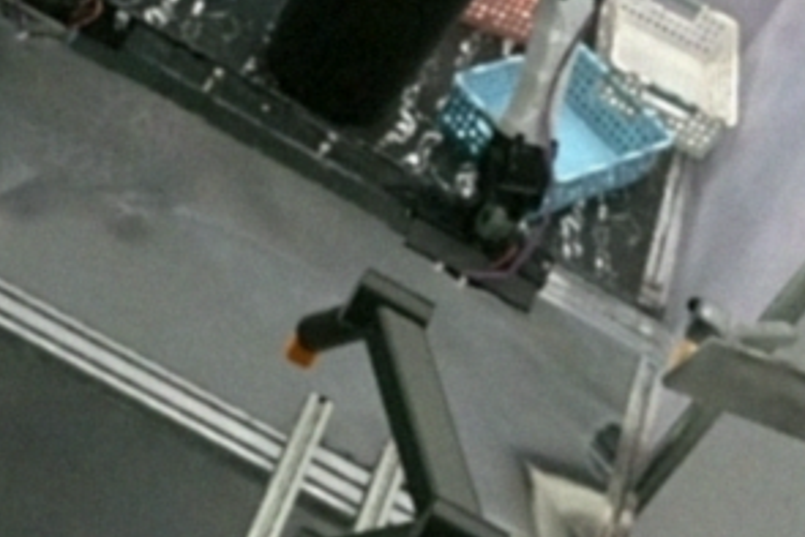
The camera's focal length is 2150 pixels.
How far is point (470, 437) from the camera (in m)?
2.471
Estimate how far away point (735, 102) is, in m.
3.145
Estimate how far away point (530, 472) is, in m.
2.478
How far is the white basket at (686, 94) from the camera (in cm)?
332.0
